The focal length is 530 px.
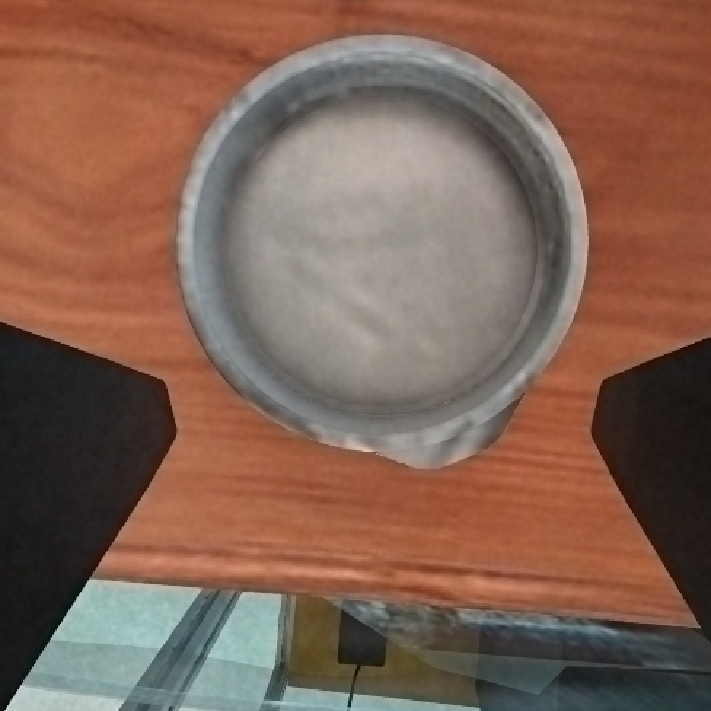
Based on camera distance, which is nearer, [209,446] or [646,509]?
[646,509]

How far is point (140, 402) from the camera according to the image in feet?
0.278

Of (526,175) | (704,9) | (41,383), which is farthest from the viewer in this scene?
(704,9)

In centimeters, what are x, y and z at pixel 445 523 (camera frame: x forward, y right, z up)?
(14.8, 2.5, -4.7)

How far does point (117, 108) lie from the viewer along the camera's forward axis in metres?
0.144

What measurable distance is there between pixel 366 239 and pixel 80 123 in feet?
0.321

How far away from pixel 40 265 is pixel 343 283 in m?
0.099

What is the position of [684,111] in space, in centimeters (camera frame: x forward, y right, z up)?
(13.2, 8.6, 6.4)

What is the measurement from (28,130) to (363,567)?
0.488 ft

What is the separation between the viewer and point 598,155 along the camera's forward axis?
13.5cm

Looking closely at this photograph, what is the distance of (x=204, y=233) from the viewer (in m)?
0.093

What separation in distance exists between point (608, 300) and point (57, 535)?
13.1 cm

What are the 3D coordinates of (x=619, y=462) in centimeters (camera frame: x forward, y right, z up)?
(8.1, 4.2, -1.7)

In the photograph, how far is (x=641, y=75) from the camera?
5.19 inches

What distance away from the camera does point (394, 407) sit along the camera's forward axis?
0.324 ft

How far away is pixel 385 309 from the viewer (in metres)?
0.097

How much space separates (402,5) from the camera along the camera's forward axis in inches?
5.33

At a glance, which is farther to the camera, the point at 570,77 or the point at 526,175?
the point at 570,77

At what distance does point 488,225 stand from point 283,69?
0.043 meters

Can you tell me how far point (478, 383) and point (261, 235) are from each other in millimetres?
48

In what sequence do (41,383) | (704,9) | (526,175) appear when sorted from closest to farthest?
1. (41,383)
2. (526,175)
3. (704,9)

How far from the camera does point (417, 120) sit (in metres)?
0.094
